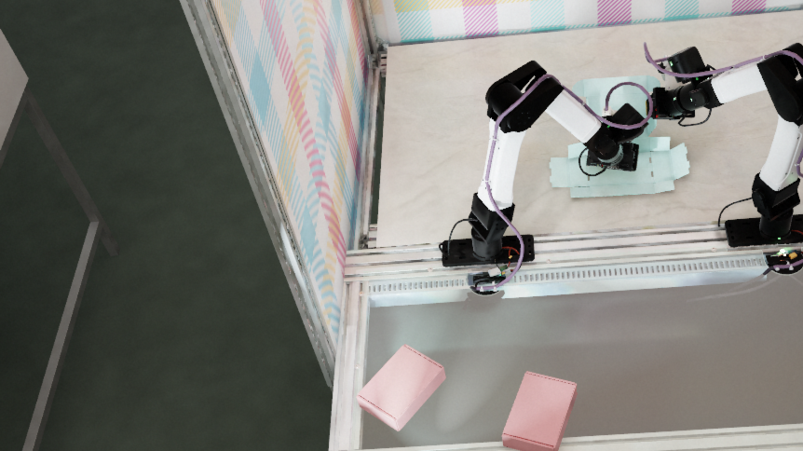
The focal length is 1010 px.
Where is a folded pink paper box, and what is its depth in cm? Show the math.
Position in the image: (393, 405)
Opposite edges: (375, 416), (427, 357)
Apparent size = √((427 − 375)² + (416 − 357)²) = 79 px
Real size ≈ 15.5 cm
Distance = focal length × real size / apparent size = 1010 × 15.5 / 79 = 198.2 cm
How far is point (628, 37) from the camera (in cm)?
261.0
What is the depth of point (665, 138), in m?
2.319
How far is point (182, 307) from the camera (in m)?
3.189
